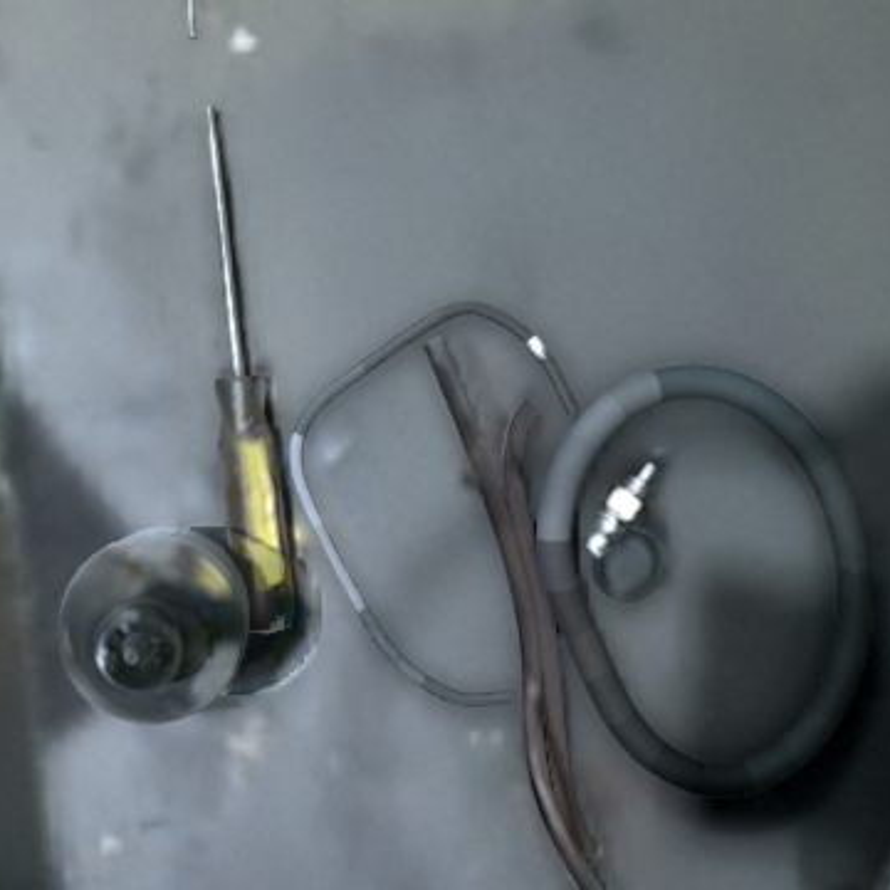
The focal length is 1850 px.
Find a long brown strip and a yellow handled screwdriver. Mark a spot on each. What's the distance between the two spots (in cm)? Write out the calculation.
Long brown strip: at (525, 535), depth ~ 68.3 cm
Yellow handled screwdriver: at (253, 456), depth ~ 67.0 cm
Difference in the image plane ~ 10.4 cm
Depth difference = 68.3 - 67.0 = 1.3 cm
Straight-line distance = sqrt(difference in the image plane**2 + depth difference**2) = sqrt(10.4**2 + 1.3**2) = 10.5 cm
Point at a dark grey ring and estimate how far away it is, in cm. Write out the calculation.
Location: (631, 562)
Opposite edges: (603, 592), (654, 541)
Size in the image = sqrt((654 - 603)**2 + (592 - 541)**2) = 72 px
Actual size ~ 2.7 cm
Distance = focal length * actual size / size in the image = 1850 * 2.7 / 72 = 69.4 cm
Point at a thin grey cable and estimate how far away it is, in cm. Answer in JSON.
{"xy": [347, 584], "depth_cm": 68.5}
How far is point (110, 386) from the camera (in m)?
0.69
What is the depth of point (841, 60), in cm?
70.0
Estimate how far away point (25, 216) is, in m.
0.69
